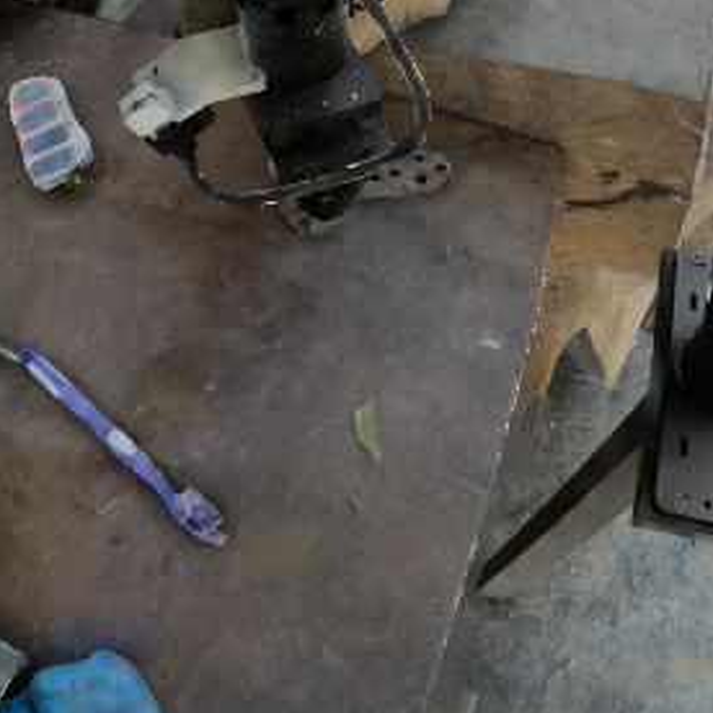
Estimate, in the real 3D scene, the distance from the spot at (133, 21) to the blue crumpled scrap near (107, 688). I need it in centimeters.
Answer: 86.7 centimetres
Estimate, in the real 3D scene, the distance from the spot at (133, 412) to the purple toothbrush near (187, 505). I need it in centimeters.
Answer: 7.3 centimetres
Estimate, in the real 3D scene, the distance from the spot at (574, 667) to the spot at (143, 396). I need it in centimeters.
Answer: 84.1 centimetres
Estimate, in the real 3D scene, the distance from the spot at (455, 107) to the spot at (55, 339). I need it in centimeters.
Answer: 34.3 centimetres
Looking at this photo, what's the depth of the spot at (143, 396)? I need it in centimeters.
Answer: 43.7 centimetres
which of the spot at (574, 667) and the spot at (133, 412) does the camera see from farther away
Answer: The spot at (574, 667)
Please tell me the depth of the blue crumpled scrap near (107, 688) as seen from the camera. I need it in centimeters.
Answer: 34.7 centimetres
